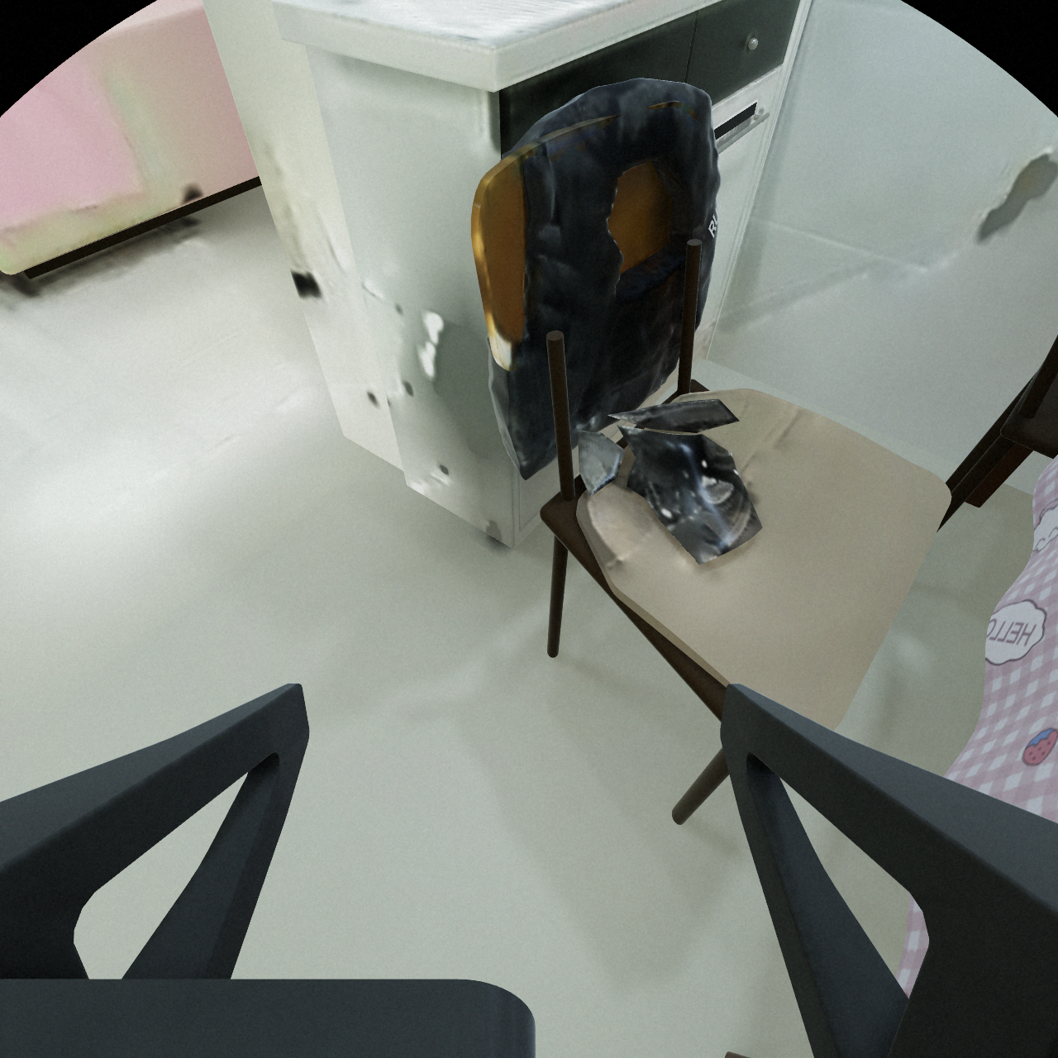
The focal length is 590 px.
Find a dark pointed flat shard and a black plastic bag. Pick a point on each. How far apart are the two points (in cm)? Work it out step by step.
Dark pointed flat shard: pixel (664, 420), depth ≈ 79.2 cm
Black plastic bag: pixel (702, 478), depth ≈ 74.3 cm
Difference in the image plane ≈ 9.1 cm
Depth difference = 79.2 − 74.3 = 4.9 cm
Distance = √(difference in the image plane² + depth difference²) = √(9.1² + 4.9²) = 10.3 cm
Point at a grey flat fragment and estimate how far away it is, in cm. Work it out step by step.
Location: (599, 474)
Edge pixels: (578, 463), (621, 463)
Apparent span = 621 − 578 = 43 px
Actual span ≈ 5.8 cm
Depth = focal length × actual span ÷ apparent span = 590 × 5.8 ÷ 43 = 79.6 cm
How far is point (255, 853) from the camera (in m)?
0.104
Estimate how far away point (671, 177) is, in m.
0.766
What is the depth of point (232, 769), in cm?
9.6
